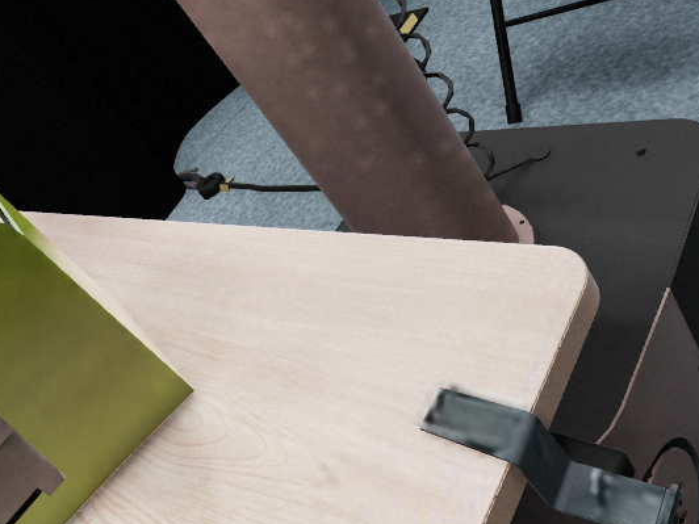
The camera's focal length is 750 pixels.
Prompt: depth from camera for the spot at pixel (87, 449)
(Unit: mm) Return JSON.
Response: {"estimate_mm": 380}

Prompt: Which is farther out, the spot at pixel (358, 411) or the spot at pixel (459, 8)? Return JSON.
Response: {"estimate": "spot at pixel (459, 8)"}

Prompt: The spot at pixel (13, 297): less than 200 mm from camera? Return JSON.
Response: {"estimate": false}

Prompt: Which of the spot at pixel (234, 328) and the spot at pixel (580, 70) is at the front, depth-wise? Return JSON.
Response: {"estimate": "spot at pixel (234, 328)"}

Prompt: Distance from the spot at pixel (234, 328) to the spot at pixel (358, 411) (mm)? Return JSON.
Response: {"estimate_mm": 116}

